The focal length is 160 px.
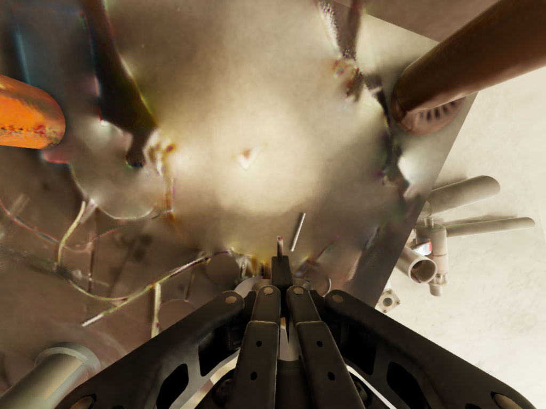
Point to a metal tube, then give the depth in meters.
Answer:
(418, 272), 0.861 meters

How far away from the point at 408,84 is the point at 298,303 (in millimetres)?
235

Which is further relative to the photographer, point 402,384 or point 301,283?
point 301,283

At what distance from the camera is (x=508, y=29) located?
0.331 ft

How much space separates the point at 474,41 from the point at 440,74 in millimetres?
25

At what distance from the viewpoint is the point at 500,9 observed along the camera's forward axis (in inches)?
4.11

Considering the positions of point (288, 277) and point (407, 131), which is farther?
point (407, 131)

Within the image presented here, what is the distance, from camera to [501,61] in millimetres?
110

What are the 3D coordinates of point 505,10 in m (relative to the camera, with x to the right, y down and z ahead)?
(0.145, -0.121, 0.102)

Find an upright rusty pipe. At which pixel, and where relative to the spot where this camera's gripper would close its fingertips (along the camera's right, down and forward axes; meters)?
(445,67), offset (0.139, -0.165, 0.006)

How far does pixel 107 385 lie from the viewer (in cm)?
4.7

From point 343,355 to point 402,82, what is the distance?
251 mm

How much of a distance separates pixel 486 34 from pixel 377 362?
0.210m

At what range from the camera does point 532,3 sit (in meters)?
0.091

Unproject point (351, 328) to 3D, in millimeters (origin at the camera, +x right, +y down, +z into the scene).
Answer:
(39, 62, 82)

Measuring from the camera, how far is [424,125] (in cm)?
19.7

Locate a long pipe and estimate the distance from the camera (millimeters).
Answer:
(508, 223), 924 millimeters

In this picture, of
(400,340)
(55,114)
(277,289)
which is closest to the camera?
(400,340)

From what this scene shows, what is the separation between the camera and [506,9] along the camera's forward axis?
0.101 m

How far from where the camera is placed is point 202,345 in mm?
74
